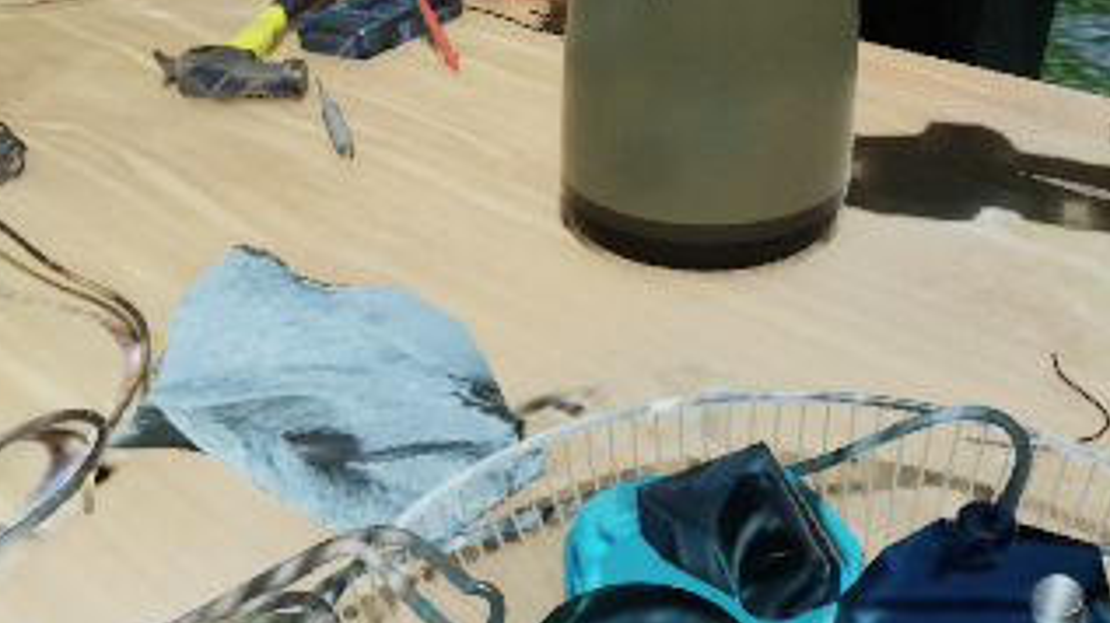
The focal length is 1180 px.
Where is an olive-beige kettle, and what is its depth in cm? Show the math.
Pixel: (709, 113)
Edges: (567, 26), (857, 26)
Apparent size = 857 - 567 = 290 px
True size ≈ 13.5 cm
Distance = focal length · true size / apparent size = 1180 · 13.5 / 290 = 54.9 cm
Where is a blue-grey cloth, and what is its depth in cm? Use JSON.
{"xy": [386, 390], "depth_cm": 50.3}
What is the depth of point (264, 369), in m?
0.53
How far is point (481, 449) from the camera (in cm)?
46.9
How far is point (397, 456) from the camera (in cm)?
46.0
